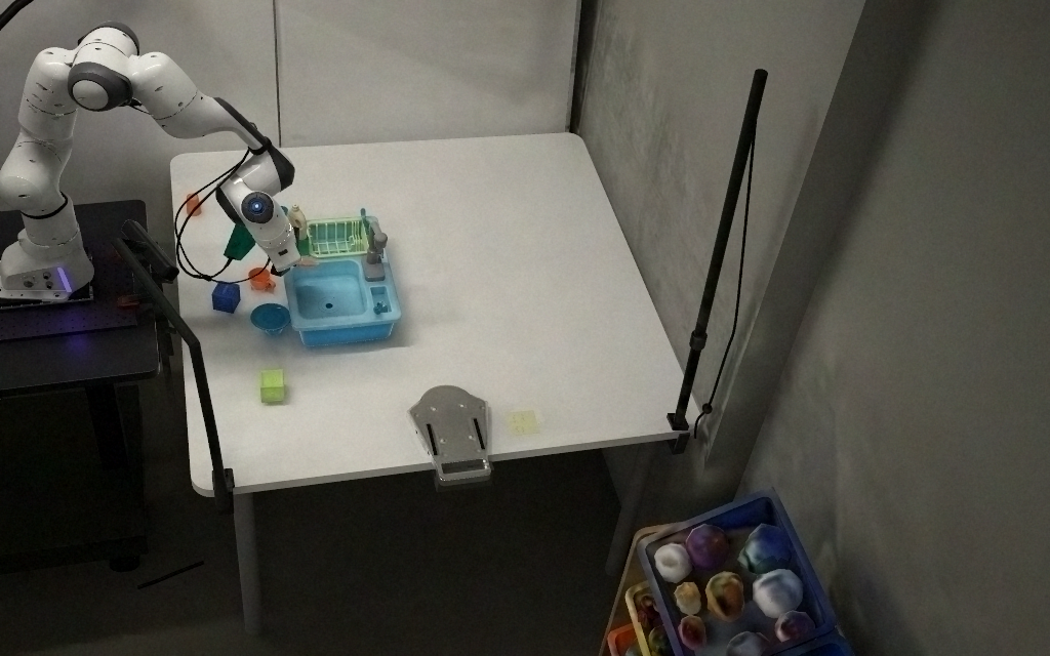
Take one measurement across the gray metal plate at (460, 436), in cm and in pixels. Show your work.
Physical size ≈ 16.0 cm
Opposite edges: (419, 440), (488, 434)
Apparent size = sqrt((488 - 419)^2 + (440 - 434)^2) = 69 px
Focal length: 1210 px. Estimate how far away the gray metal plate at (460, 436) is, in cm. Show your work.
Distance from the camera = focal length * physical size / apparent size = 1210 * 16.0 / 69 = 280.6 cm
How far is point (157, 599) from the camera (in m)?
3.282
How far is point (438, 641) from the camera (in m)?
3.285
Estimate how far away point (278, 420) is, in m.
2.814
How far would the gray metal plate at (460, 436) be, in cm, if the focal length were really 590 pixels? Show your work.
Distance from the camera = focal length * physical size / apparent size = 590 * 16.0 / 69 = 136.8 cm
